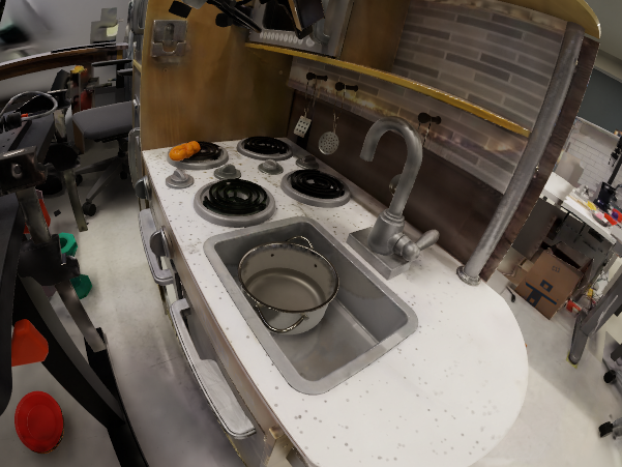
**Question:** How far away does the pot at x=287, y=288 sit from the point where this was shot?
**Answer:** around 439 mm

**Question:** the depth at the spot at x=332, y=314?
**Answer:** around 415 mm

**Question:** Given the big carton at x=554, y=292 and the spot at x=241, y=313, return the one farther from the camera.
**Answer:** the big carton at x=554, y=292

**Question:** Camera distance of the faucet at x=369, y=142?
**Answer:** around 401 mm

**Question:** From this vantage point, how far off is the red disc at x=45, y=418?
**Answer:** around 467 mm

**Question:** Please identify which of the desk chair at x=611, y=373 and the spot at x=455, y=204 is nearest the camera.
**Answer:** the spot at x=455, y=204

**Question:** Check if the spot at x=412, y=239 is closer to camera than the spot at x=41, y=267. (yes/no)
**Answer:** no

